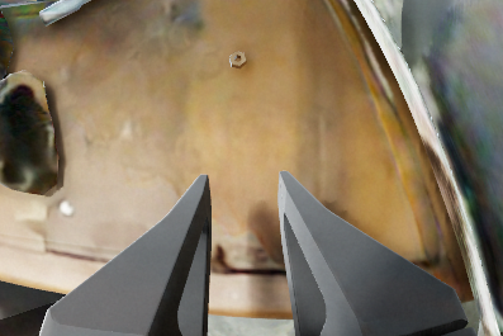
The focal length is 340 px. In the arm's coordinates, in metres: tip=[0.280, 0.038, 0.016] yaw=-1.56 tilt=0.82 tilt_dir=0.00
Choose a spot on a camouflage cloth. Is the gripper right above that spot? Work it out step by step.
Camouflage cloth: at (5, 129)
Where the gripper would land: (242, 192)
Error right in the image ≈ -0.108 m
Error up in the image ≈ 0.026 m
Image right, in the arm's axes = (cos(yaw), sin(yaw)) = (cos(-1.56), sin(-1.56)) = (0.011, -1.000)
Image up, in the arm's axes = (-sin(yaw), cos(yaw)) = (1.000, 0.011)
Move = error right × image right + error up × image up = -0.108 × (0.011, -1.000) + 0.026 × (1.000, 0.011) = (0.025, 0.108) m
Goal = tip + move = (0.280, 0.038) + (0.025, 0.108) = (0.305, 0.146) m
Length of the move = √(0.025² + 0.108²) = 0.111 m
Lined up (within 0.02 m)? 0.111 ≥ 0.02, so no
